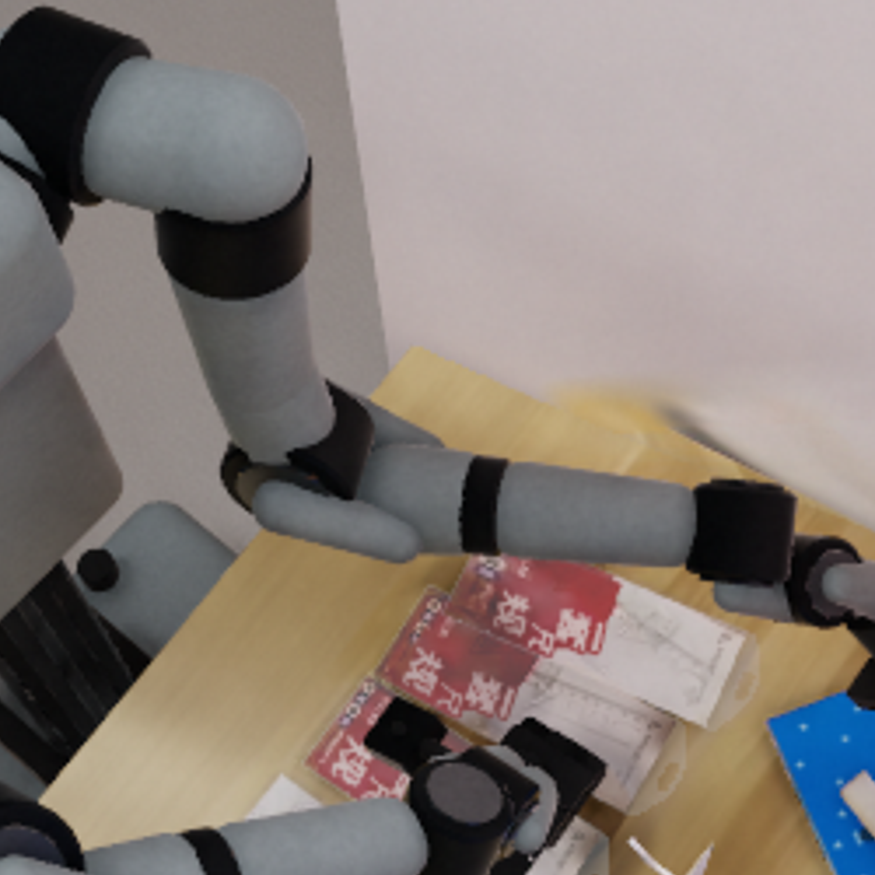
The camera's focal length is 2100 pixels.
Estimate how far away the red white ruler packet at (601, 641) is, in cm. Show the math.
Physical span ≈ 8.2 cm
Endpoints: (586, 678), (628, 581)
Span in pixels = √((628 − 586)² + (678 − 581)²) = 106 px
Depth = focal length × physical span ÷ span in pixels = 2100 × 8.2 ÷ 106 = 162.5 cm
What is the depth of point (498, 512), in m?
1.308
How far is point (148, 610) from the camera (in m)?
2.180
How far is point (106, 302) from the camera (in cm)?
254.0
